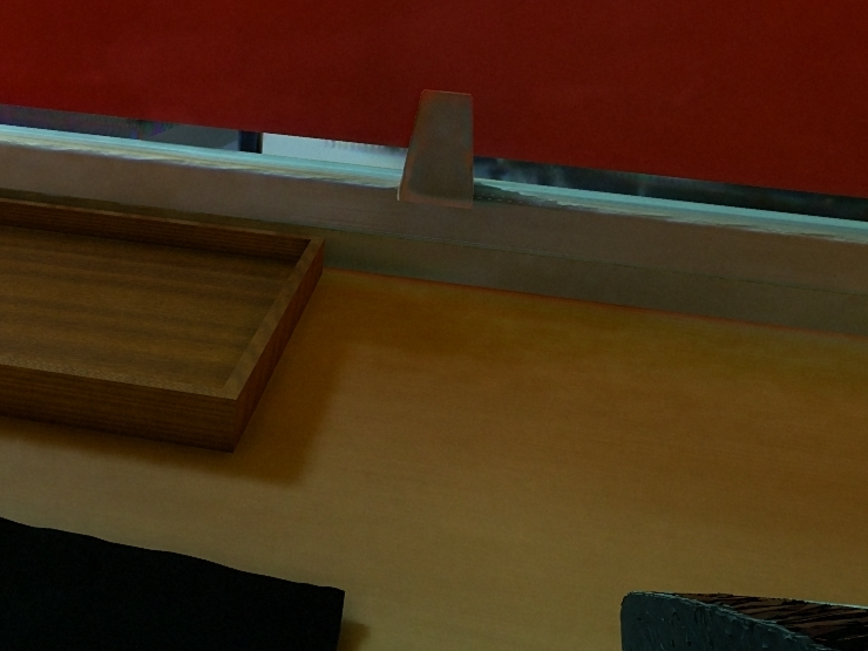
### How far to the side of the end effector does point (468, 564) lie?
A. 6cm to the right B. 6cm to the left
A

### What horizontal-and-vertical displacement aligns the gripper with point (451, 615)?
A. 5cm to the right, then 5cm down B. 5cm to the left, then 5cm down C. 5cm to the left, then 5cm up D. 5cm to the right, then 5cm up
A

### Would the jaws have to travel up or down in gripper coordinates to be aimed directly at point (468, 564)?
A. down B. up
A

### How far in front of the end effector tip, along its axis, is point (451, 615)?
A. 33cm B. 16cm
B

